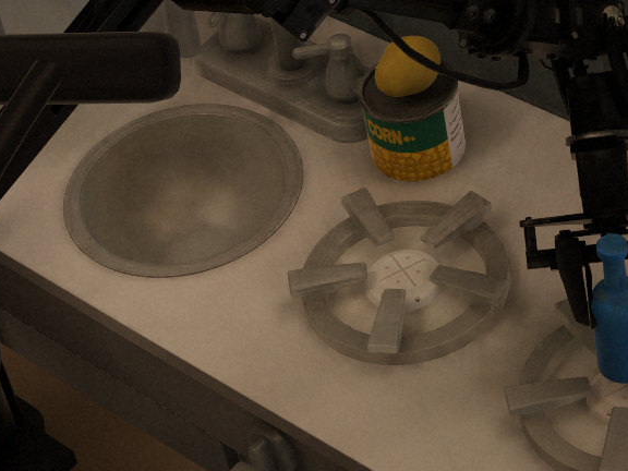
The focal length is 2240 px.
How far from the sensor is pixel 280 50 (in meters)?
1.518

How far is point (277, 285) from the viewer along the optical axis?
141.9 centimetres

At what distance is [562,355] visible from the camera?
1.334 m

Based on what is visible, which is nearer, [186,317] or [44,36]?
[44,36]

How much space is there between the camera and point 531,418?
4.255 feet

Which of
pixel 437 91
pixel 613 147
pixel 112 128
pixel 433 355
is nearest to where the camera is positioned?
pixel 613 147

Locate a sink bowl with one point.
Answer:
[183, 220]

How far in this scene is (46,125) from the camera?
1076 millimetres

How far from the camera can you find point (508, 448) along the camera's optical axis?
129.8cm

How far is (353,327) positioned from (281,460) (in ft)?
0.309

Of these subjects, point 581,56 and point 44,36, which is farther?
point 581,56

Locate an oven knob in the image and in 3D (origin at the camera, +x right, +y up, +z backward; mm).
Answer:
(277, 454), at (-23, -135, -1385)

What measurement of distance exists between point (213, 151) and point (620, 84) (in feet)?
1.274

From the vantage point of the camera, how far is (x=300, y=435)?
134.0cm

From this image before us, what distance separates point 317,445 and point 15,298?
1.013ft

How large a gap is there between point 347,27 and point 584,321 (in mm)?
408

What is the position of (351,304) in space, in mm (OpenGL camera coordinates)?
(23, -43, -1395)

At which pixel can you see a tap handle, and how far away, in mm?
(352, 69), 1490 mm

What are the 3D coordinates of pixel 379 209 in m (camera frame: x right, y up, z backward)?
(0.042, 0.016, -1.436)

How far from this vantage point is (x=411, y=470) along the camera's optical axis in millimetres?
1298
